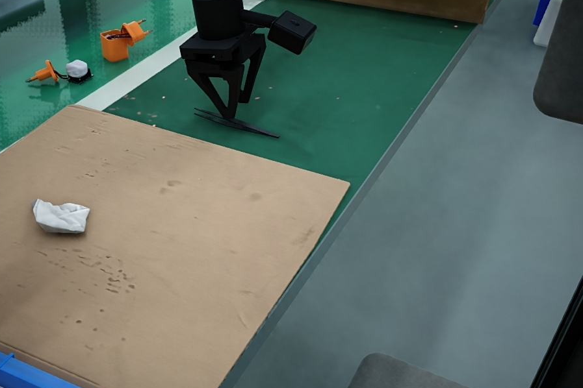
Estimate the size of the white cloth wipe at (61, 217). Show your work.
Actual size ≈ 4.9 cm
Endpoints: (34, 214), (85, 220)
Apparent size = √((85 - 34)² + (220 - 214)²) = 51 px
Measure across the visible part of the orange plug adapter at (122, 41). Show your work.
Actual size ≈ 8.1 cm
Endpoints: (102, 51), (152, 29)
Apparent size = √((152 - 102)² + (51 - 29)²) = 55 px
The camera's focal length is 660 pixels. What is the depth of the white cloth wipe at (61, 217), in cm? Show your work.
Depth = focal length · actual size / apparent size = 660 · 4.9 / 51 = 63.4 cm
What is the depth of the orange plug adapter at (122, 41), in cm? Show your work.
Depth = focal length · actual size / apparent size = 660 · 8.1 / 55 = 97.2 cm
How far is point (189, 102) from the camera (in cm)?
87.6
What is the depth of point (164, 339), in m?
0.55
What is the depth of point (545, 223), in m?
1.95
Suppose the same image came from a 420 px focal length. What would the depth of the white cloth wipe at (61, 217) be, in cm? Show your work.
Depth = focal length · actual size / apparent size = 420 · 4.9 / 51 = 40.4 cm
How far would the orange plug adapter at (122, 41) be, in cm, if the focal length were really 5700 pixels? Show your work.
Depth = focal length · actual size / apparent size = 5700 · 8.1 / 55 = 839.5 cm
